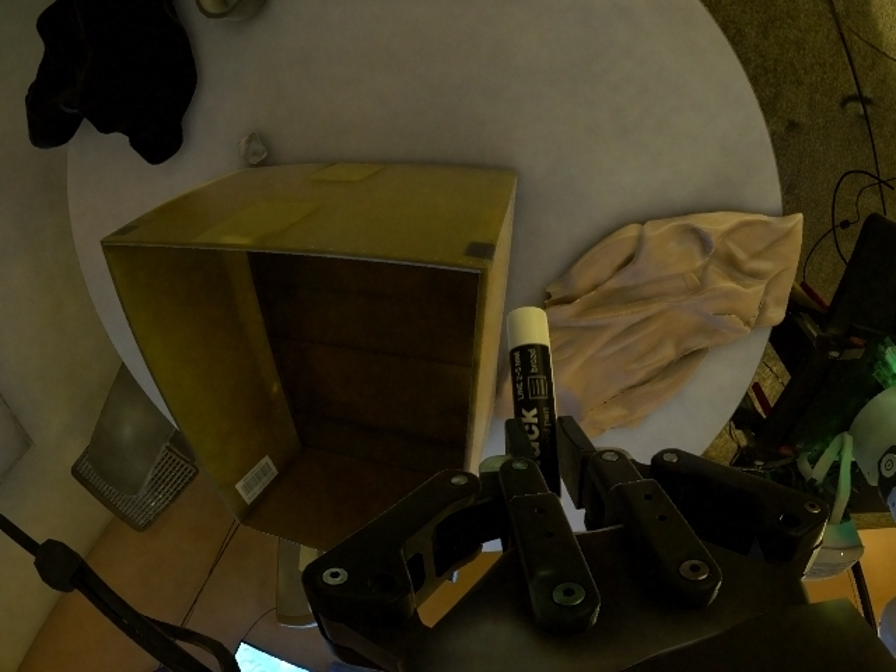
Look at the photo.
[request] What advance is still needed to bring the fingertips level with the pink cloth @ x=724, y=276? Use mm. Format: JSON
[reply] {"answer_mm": 293}
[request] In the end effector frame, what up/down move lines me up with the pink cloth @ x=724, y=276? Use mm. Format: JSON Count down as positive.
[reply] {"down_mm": -62}
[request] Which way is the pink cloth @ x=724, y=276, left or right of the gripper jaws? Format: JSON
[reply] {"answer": "right"}
